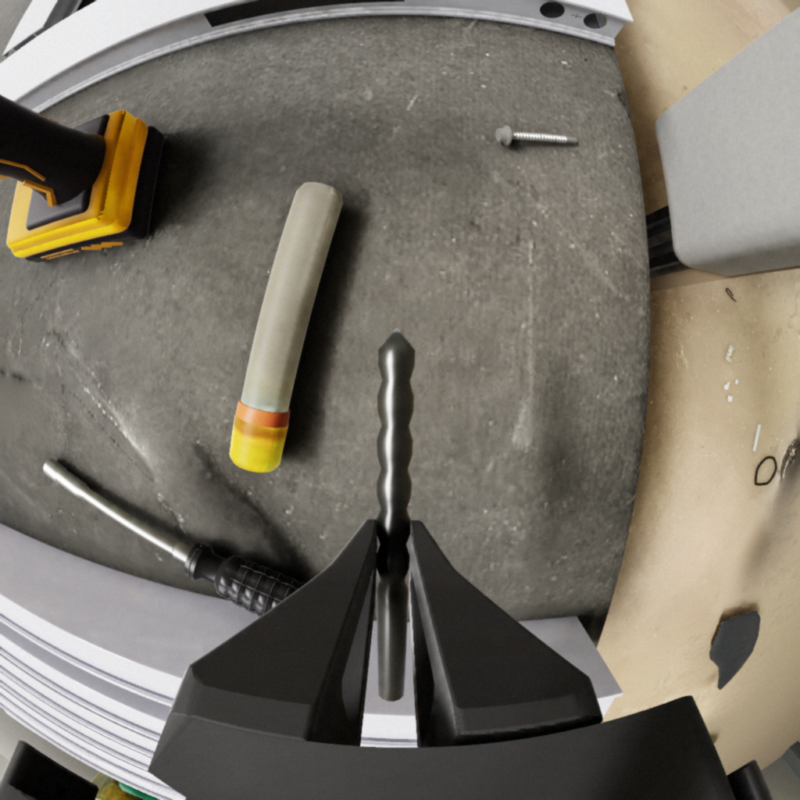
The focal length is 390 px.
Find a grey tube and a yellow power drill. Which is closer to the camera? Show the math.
Grey tube: at (266, 436), depth ≈ 18.6 cm
Yellow power drill: at (75, 191), depth ≈ 13.8 cm
Comparison: 13.8 < 18.6
Answer: yellow power drill
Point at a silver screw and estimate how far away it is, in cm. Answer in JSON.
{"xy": [501, 136], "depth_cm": 18.0}
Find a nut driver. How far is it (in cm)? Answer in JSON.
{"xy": [263, 592], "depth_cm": 19.9}
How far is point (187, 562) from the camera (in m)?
0.200
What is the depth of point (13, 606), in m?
0.155
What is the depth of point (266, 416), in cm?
18.4
